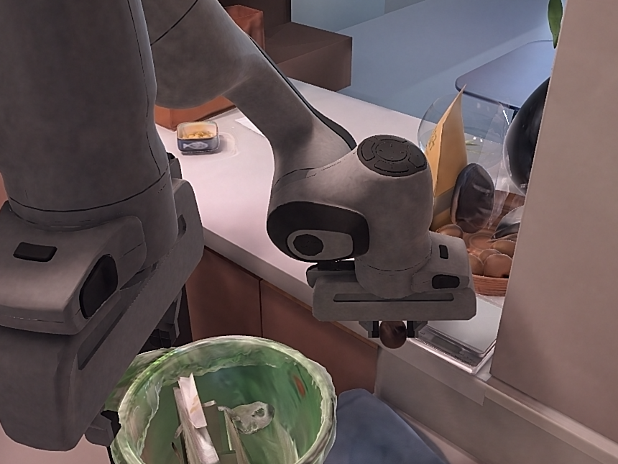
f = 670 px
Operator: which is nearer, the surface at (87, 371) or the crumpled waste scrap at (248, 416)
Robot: The surface at (87, 371).
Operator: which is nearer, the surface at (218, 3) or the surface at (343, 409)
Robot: The surface at (218, 3).
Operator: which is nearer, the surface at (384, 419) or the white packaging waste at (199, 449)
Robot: The white packaging waste at (199, 449).
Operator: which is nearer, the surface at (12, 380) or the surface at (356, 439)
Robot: The surface at (12, 380).
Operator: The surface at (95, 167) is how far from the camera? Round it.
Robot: 33 cm.
